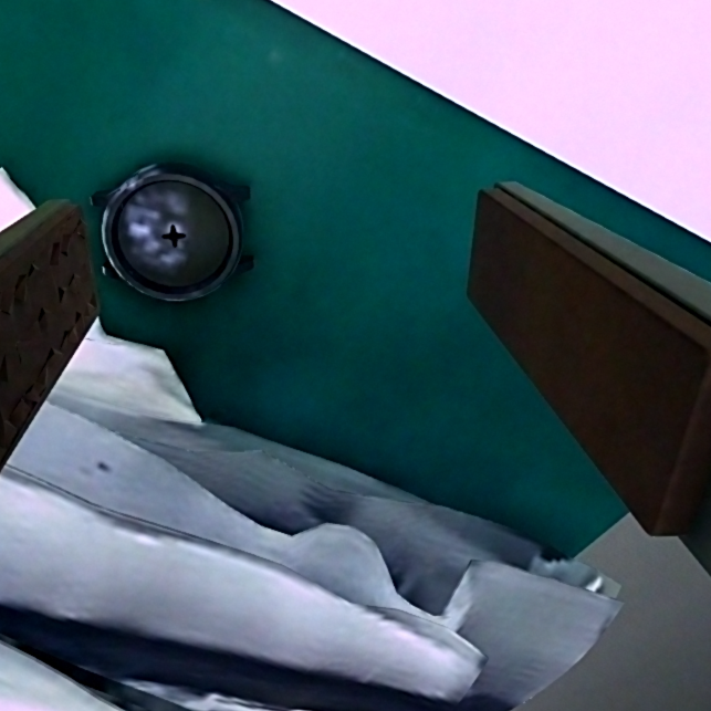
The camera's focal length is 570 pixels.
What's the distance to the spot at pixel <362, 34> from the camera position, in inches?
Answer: 6.8
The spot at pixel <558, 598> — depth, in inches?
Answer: 8.4
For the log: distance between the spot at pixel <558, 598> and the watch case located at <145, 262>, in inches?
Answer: 7.2
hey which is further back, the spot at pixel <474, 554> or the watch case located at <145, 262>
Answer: spot at pixel <474, 554>
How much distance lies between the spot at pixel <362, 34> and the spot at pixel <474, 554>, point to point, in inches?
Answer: 7.9
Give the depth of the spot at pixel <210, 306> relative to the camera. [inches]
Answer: 8.4
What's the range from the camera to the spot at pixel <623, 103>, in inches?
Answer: 7.8
